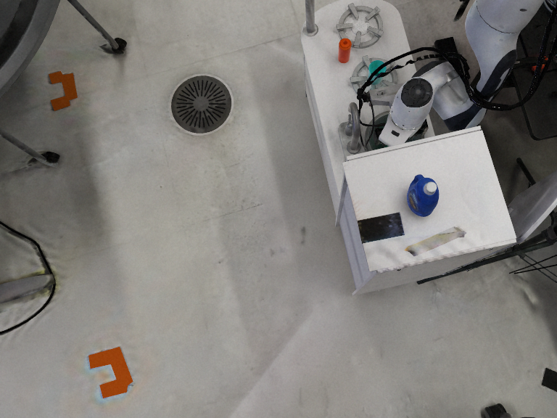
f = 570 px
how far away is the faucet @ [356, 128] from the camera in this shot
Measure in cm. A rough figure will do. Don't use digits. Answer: One hundred forty-six centimetres
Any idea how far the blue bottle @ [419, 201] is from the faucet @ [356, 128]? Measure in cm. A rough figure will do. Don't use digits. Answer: Forty-one centimetres
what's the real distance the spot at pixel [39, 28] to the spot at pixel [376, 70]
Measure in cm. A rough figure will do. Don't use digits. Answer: One hundred five centimetres
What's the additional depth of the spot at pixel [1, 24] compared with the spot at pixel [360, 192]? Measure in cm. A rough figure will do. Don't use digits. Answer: Forty-two centimetres
